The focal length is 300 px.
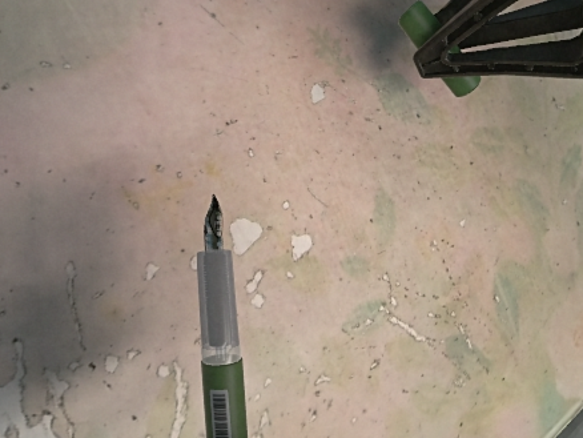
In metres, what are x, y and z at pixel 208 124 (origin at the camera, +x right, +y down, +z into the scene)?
(-0.050, -0.050, 0.169)

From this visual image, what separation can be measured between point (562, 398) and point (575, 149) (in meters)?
0.204

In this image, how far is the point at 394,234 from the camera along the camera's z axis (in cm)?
21.8

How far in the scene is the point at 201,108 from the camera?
0.168m

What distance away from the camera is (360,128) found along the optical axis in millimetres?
218

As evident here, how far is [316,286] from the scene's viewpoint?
7.26 inches

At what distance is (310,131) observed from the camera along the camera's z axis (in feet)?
0.655

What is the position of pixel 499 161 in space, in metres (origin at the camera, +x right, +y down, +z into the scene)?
(0.145, -0.037, 0.276)

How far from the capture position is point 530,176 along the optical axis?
290 millimetres

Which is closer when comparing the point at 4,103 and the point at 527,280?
the point at 4,103

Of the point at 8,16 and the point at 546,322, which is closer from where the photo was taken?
the point at 8,16

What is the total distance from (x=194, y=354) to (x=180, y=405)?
0.086ft

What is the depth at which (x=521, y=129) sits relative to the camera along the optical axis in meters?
0.293

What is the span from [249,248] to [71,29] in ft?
0.463

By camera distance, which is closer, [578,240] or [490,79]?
[490,79]

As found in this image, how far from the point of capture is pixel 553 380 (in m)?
0.275

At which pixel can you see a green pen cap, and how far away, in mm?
(419, 15), 185 mm

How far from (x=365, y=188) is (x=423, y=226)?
5.2 centimetres
